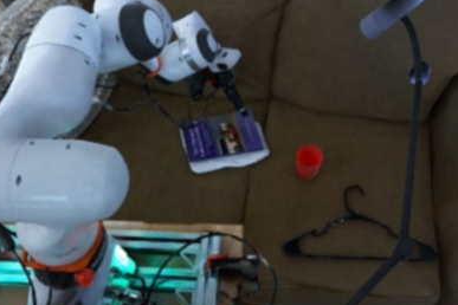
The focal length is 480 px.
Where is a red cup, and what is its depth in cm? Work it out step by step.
Location: (308, 162)
Opposite edges: (310, 144), (310, 178)
Size in pixels = 178 - 144 = 34 px
Real size ~ 9.9 cm
Depth = focal length * real size / size in pixels = 480 * 9.9 / 34 = 139.8 cm
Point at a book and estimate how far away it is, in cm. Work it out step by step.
Location: (218, 135)
Opposite edges: (184, 143), (256, 129)
Size in pixels = sqrt((256 - 184)**2 + (143 - 129)**2) = 73 px
Real size ~ 22.4 cm
Depth = focal length * real size / size in pixels = 480 * 22.4 / 73 = 147.3 cm
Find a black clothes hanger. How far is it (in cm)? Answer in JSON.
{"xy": [288, 247], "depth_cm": 125.2}
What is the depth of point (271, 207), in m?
1.327
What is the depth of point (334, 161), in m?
1.447
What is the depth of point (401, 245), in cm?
64.2
